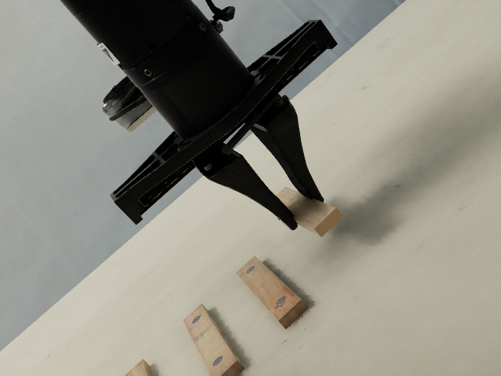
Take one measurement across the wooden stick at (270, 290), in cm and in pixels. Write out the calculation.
Actual size ~ 1.8 cm
Opposite edges: (260, 300), (282, 281)
Size in the image = sqrt((282 - 260)**2 + (300 - 281)**2) = 29 px
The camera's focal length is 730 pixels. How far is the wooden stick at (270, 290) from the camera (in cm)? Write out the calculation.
Distance = focal length * actual size / size in the image = 730 * 1.8 / 29 = 45.3 cm
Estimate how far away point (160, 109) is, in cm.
41.9
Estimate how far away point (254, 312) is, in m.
0.46
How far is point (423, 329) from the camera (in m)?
0.33
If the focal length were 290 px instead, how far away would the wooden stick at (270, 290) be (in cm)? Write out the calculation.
Distance = focal length * actual size / size in the image = 290 * 1.8 / 29 = 18.0 cm
